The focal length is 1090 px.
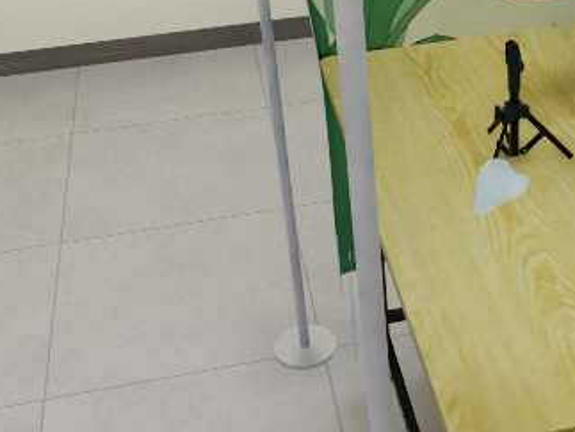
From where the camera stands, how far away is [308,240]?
2819 mm

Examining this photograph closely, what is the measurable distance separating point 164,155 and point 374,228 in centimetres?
241.1

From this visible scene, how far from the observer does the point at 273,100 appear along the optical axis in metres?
2.11

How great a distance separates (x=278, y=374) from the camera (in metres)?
2.41

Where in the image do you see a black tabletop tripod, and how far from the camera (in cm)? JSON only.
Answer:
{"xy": [518, 112], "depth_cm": 158.5}

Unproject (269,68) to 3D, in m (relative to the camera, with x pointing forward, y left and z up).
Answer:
(2.075, 0.033, 0.281)

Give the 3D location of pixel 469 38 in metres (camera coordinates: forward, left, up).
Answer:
(2.019, -0.341, 0.336)

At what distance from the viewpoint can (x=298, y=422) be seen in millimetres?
2280

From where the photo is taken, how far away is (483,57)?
194.3cm

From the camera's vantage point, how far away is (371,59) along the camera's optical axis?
1.98 metres

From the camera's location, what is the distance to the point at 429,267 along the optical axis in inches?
56.44

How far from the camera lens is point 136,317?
8.648 ft

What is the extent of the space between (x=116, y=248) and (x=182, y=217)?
0.20m

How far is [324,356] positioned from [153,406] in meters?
0.37
